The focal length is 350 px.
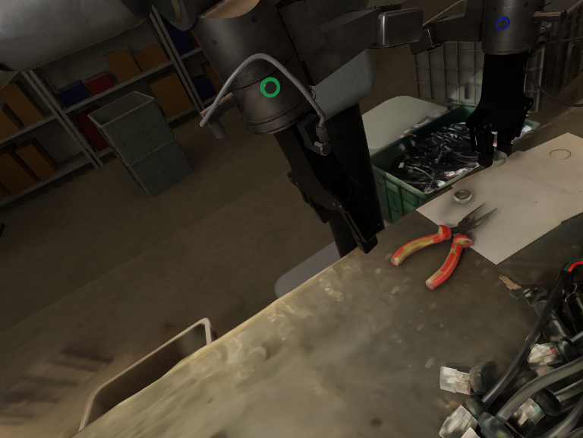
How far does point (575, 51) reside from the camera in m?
1.33

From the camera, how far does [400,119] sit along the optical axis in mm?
1767

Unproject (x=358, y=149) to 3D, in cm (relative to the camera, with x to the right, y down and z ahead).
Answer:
(13.2, -13.6, 69.0)

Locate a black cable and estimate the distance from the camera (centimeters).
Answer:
(476,409), 30.5 centimeters

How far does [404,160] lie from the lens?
1581 millimetres

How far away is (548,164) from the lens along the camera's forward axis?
0.53m

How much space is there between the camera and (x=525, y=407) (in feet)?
0.98

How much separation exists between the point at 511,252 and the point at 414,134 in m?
1.28

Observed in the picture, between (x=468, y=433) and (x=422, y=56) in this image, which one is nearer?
(x=468, y=433)

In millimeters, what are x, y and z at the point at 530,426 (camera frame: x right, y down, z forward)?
(195, 169, 288)

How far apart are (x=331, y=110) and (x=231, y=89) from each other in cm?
38.9

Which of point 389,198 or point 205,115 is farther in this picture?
point 389,198

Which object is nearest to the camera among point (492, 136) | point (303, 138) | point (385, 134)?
point (303, 138)

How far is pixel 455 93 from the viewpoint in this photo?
5.131 feet

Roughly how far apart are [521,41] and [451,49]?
1262 mm

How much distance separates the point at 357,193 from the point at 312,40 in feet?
0.40

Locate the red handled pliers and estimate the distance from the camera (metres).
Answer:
(452,261), 0.436 metres

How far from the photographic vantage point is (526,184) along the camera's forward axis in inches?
20.10

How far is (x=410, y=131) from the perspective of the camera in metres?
1.68
